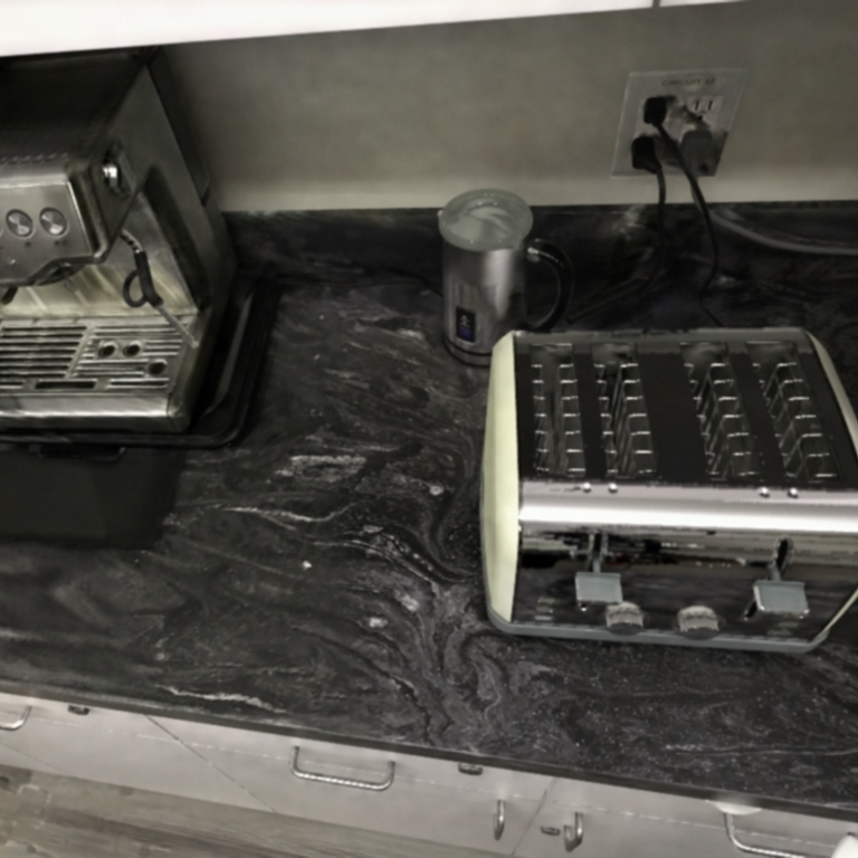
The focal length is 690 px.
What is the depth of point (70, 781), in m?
1.440
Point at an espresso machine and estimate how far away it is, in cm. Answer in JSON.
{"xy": [46, 137], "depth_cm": 61.0}
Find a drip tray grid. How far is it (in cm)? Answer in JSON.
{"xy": [173, 366], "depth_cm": 80.3}
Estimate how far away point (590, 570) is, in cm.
55.1
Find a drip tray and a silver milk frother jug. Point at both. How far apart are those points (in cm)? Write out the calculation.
Drip tray: at (155, 415), depth ≈ 76.9 cm
Silver milk frother jug: at (474, 299), depth ≈ 74.9 cm
Offset in the image plane ≈ 37.4 cm
Depth offset = 76.9 - 74.9 = 2.0 cm
Distance = √(offset in the image plane² + depth offset²) = √(37.4² + 2.0²) = 37.5 cm
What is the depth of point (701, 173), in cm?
75.9
